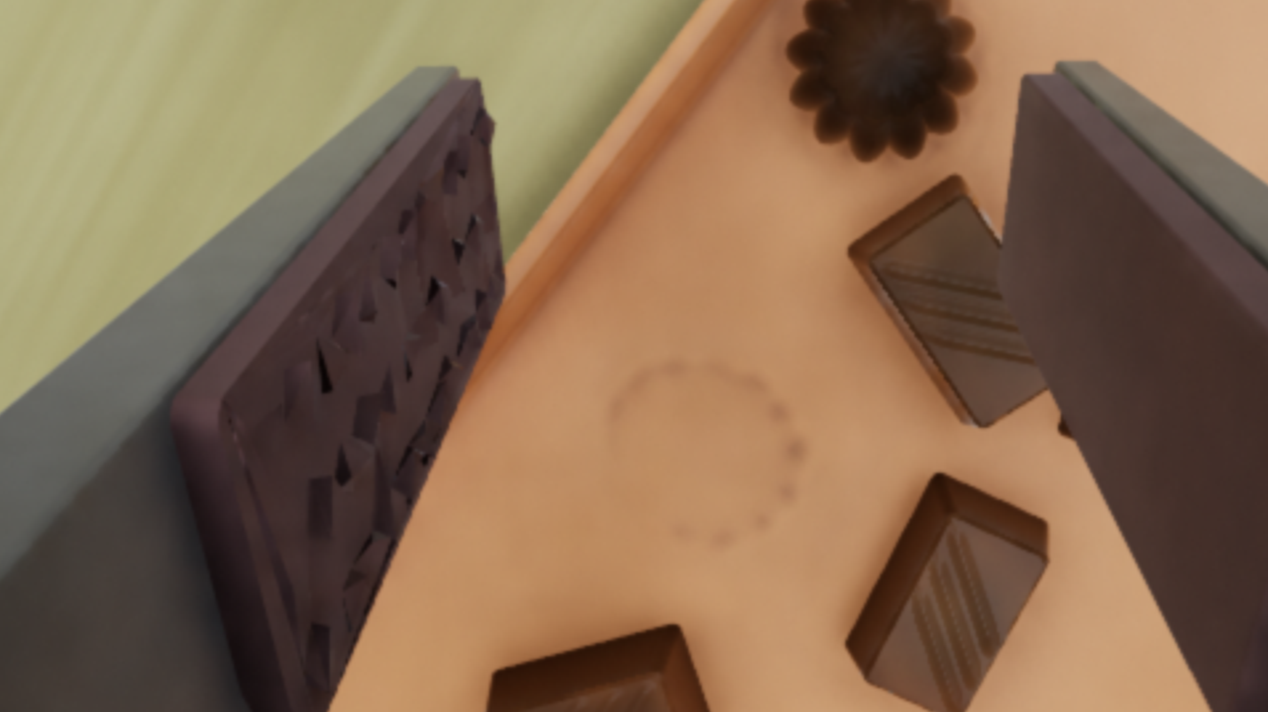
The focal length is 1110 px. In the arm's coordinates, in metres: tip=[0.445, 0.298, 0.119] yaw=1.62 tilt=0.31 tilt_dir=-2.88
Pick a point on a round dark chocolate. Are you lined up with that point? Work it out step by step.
Round dark chocolate: pixel (913, 57)
Going straight down, the gripper lands at: (784, 171)
Offset right in the picture ≈ 0.019 m
Offset up in the picture ≈ 0.016 m
Picture right, in the arm's axes = (cos(yaw), sin(yaw)) = (cos(1.62), sin(1.62)) = (-0.049, 0.999)
Picture up, in the arm's axes = (-sin(yaw), cos(yaw)) = (-0.999, -0.049)
Move = offset right × picture right + offset up × picture up = 0.019 × (-0.049, 0.999) + 0.016 × (-0.999, -0.049) = (-0.017, 0.018) m
New position = tip + move = (0.445, 0.298) + (-0.017, 0.018) = (0.428, 0.316) m
Length of the move = √((-0.017)² + 0.018²) = 0.025 m
Lined up (within 0.02 m)? 0.025 ≥ 0.02, so no
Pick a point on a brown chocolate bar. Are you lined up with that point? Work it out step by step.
Brown chocolate bar: pixel (955, 636)
Going straight down, the gripper lands at: (784, 171)
Offset right in the picture ≈ 0.028 m
Offset up in the picture ≈ -0.073 m
Picture right, in the arm's axes = (cos(yaw), sin(yaw)) = (cos(1.62), sin(1.62)) = (-0.049, 0.999)
Picture up, in the arm's axes = (-sin(yaw), cos(yaw)) = (-0.999, -0.049)
Move = offset right × picture right + offset up × picture up = 0.028 × (-0.049, 0.999) + (-0.073) × (-0.999, -0.049) = (0.072, 0.032) m
New position = tip + move = (0.445, 0.298) + (0.072, 0.032) = (0.517, 0.330) m
Length of the move = √(0.072² + 0.032²) = 0.079 m
Lined up (within 0.02 m)? 0.079 ≥ 0.02, so no
